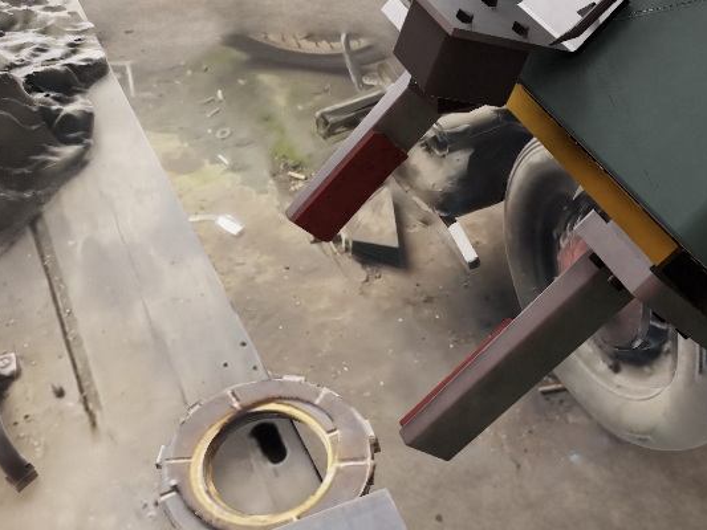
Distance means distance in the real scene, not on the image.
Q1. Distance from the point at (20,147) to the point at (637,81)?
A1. 50.2 cm.

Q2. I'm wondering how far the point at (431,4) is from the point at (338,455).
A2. 26.0 cm.

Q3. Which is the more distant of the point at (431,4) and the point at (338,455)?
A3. The point at (338,455).

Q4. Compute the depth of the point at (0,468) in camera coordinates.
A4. 43.9 cm.

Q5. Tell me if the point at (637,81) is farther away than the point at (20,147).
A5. No.

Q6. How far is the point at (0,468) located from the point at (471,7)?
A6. 33.0 cm.

